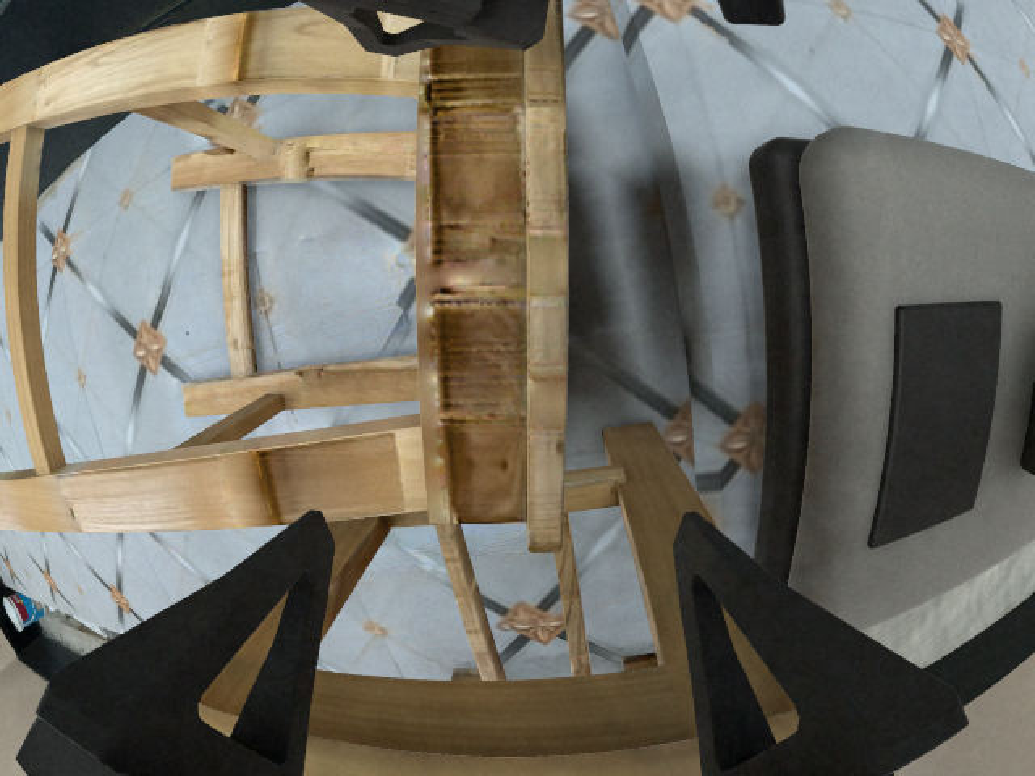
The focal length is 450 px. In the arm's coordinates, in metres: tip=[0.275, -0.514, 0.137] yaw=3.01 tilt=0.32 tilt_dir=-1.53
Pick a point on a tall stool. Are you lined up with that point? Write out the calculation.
Tall stool: pixel (511, 324)
Where the gripper would land: (523, 398)
Gap right in the picture ~ -0.006 m
Gap up in the picture ~ 0.037 m
Picture right, in the arm's axes = (cos(yaw), sin(yaw)) = (cos(3.01), sin(3.01)) = (-0.991, 0.131)
Picture up, in the arm's axes = (-sin(yaw), cos(yaw)) = (-0.131, -0.991)
Move = gap right * picture right + gap up * picture up = -0.006 * (-0.991, 0.131) + 0.037 * (-0.131, -0.991) = (0.001, -0.037) m
New position = tip + move = (0.275, -0.514) + (0.001, -0.037) = (0.276, -0.551) m
Distance to move = sqrt(0.001**2 + (-0.037)**2) = 0.037 m
Lined up (within 0.02 m)? 0.037 >= 0.02, so no
